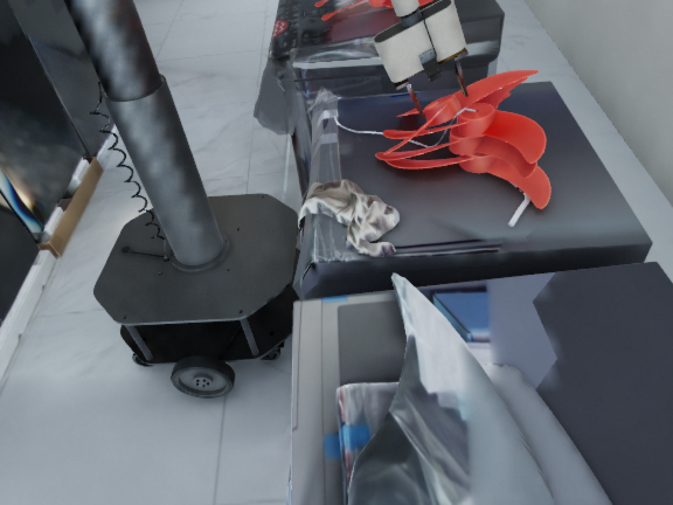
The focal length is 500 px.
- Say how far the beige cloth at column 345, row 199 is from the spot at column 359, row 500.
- approx. 559 millimeters
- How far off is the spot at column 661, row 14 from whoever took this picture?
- approx. 2117 millimeters
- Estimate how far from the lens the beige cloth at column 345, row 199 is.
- approx. 961 millimeters
